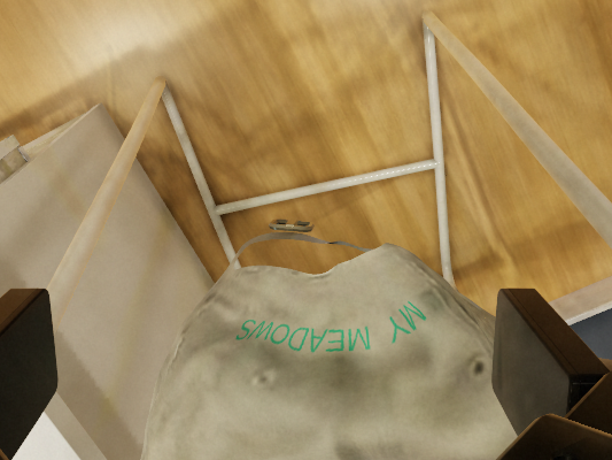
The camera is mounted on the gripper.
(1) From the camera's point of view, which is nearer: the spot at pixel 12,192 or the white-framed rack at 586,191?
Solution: Comparing the spot at pixel 12,192 with the white-framed rack at 586,191, the nearer to the camera is the white-framed rack at 586,191.
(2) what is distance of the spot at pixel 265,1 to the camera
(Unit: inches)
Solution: The depth of the spot at pixel 265,1 is 46.5 in.
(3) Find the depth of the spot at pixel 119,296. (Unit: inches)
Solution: Looking through the camera, the spot at pixel 119,296 is about 38.3 in away.
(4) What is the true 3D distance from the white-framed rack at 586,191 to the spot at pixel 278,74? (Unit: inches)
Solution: The Euclidean distance from the white-framed rack at 586,191 to the spot at pixel 278,74 measures 30.9 in.
